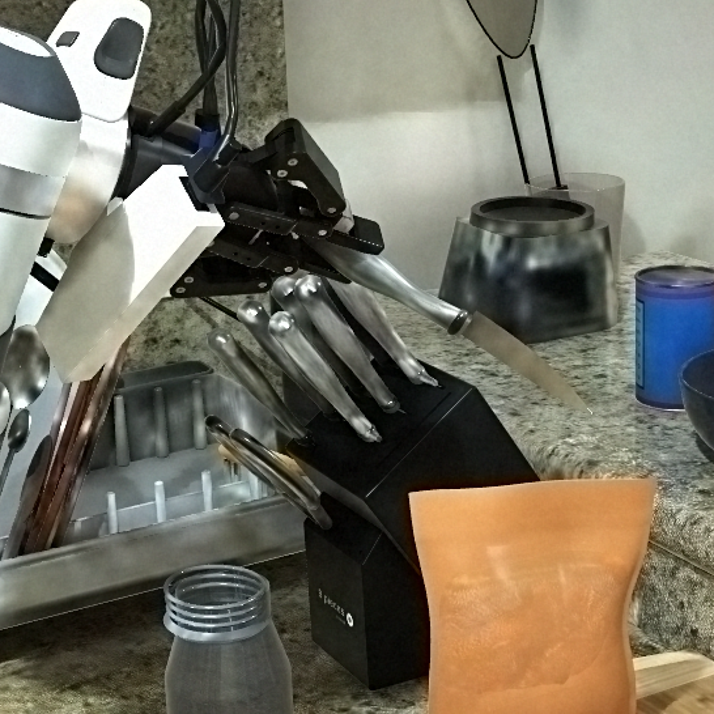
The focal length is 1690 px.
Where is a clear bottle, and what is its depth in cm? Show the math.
Location: (249, 678)
Opposite edges: (173, 640), (279, 638)
Size in the image = sqrt((279 - 173)**2 + (640 - 638)**2) = 106 px
Actual size ~ 5.6 cm
Distance from the camera = focal length * actual size / size in the image = 1690 * 5.6 / 106 = 89.3 cm
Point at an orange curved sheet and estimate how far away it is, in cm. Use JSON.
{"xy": [552, 625], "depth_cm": 95.7}
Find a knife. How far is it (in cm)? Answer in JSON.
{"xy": [383, 279], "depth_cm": 97.1}
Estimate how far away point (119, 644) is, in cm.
129.2
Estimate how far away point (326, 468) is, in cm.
119.7
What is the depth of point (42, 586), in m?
1.246
